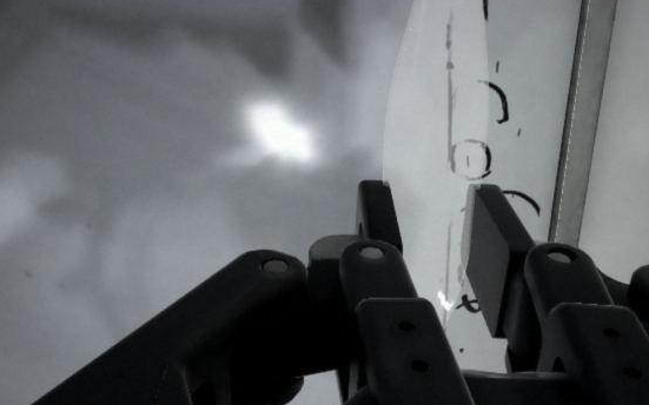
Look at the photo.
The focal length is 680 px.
For this image, determine the depth of point 70,48. Report lengths in mm. Number only. 209
How far is point 11,203 from where the picture was taken (mm)? Number only. 225
Report the depth value at point 222,19. Report lengths in mm. Number only. 216
How far apart are point 11,203 and point 118,181 in real space, point to point (mm)? Number only. 35
What depth would a depth sensor at the camera report for point 118,181 (mm)? Number only. 230
